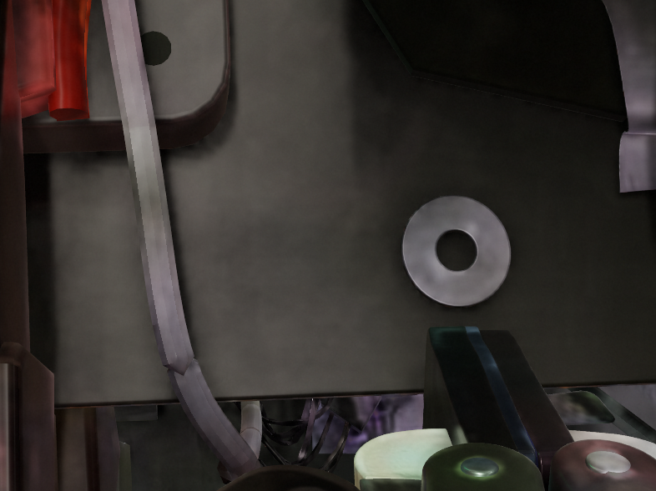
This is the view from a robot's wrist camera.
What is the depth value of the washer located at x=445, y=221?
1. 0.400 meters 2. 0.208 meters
2
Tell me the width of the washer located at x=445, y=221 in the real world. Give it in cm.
1.9 centimeters.
